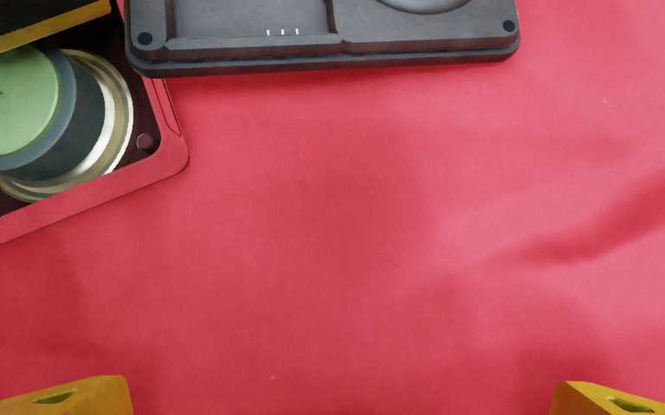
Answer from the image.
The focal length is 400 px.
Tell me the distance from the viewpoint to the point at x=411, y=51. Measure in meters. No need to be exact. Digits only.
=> 0.11
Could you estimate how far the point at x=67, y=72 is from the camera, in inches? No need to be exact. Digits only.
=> 4
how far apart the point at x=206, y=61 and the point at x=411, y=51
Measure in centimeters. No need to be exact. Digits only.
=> 6
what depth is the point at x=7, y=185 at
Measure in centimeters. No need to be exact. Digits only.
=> 12
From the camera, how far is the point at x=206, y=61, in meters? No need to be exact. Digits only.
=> 0.11
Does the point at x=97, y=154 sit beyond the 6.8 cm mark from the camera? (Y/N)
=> Y
